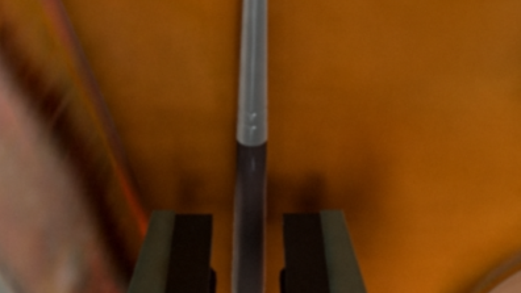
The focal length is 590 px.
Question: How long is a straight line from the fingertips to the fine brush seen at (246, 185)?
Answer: 1.5 cm

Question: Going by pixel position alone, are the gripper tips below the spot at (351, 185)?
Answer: yes

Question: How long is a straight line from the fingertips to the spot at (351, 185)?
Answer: 2.9 cm

